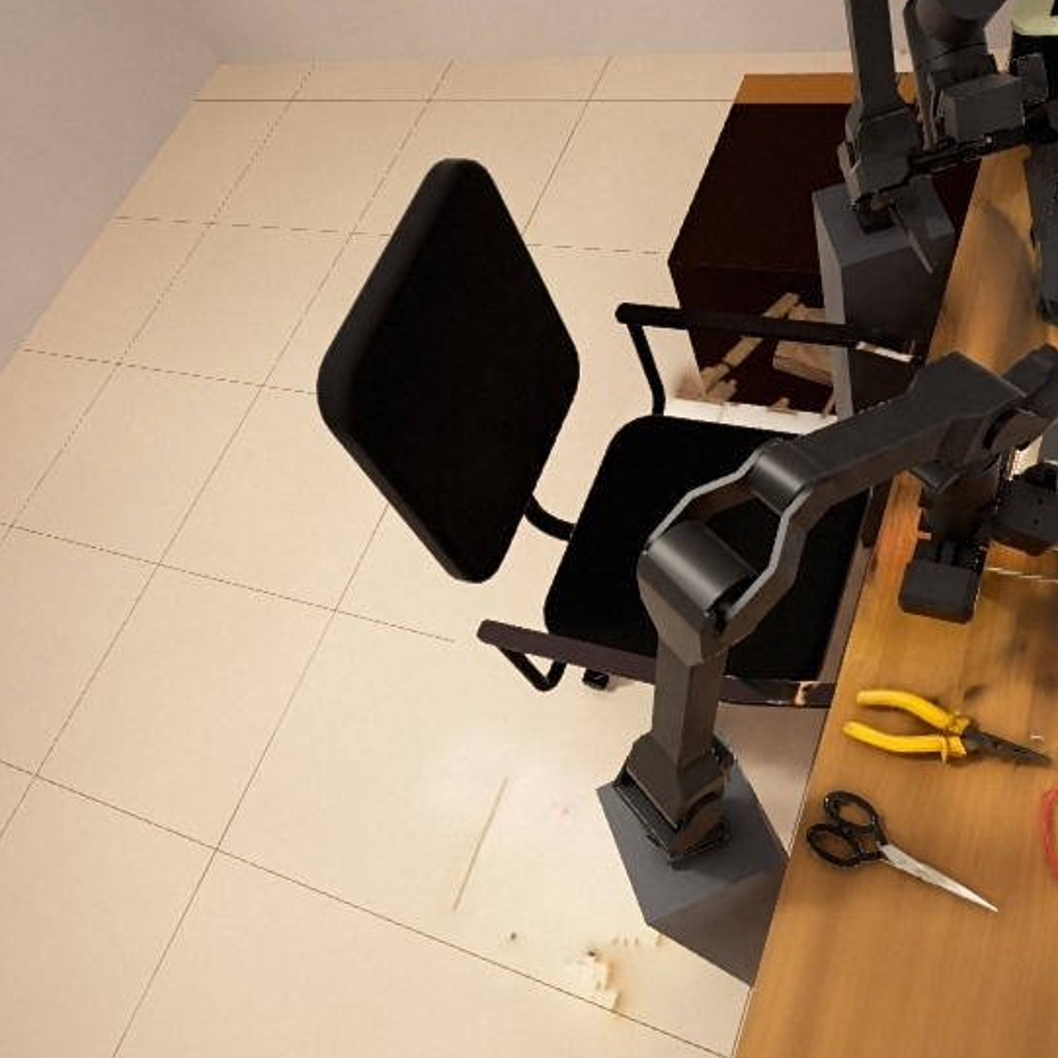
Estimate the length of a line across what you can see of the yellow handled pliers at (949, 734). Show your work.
Actual span ≈ 5.0 cm
Opposite edges: (943, 761), (956, 708)
Span in the image = √((956 − 943)² + (761 − 708)²) = 55 px
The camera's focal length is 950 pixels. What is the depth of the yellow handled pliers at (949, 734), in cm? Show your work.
Depth = focal length × actual span ÷ span in the image = 950 × 5.0 ÷ 55 = 86.4 cm
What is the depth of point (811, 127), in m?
1.777
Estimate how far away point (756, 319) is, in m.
1.305
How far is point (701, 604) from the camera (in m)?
0.586
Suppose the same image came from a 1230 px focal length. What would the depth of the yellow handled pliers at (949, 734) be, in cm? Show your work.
Depth = focal length × actual span ÷ span in the image = 1230 × 5.0 ÷ 55 = 111.8 cm
